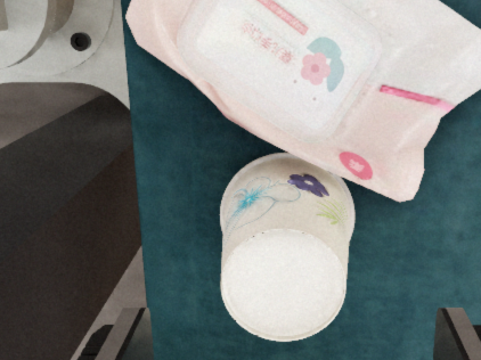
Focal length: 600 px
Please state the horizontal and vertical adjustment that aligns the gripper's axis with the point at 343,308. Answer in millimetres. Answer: right: 28 millimetres / down: 76 millimetres
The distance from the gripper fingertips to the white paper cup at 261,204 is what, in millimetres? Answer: 89 millimetres
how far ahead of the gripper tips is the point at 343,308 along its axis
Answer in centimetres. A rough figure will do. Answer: 14 centimetres
